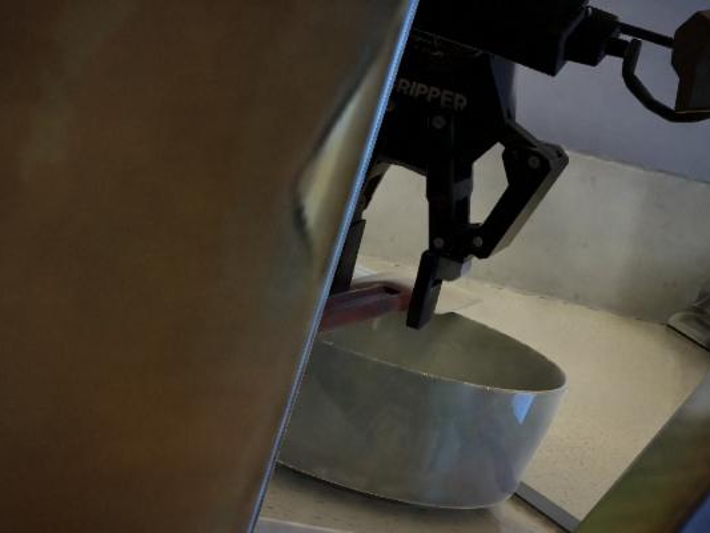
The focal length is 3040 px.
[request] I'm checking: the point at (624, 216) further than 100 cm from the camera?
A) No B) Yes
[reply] B) Yes
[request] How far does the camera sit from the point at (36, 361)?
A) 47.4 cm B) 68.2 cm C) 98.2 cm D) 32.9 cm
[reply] C) 98.2 cm
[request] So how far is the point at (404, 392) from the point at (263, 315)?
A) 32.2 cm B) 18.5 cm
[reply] A) 32.2 cm
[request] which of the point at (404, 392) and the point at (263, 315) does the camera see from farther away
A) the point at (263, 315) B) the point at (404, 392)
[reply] B) the point at (404, 392)
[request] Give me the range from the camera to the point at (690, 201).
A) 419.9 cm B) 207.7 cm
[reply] B) 207.7 cm
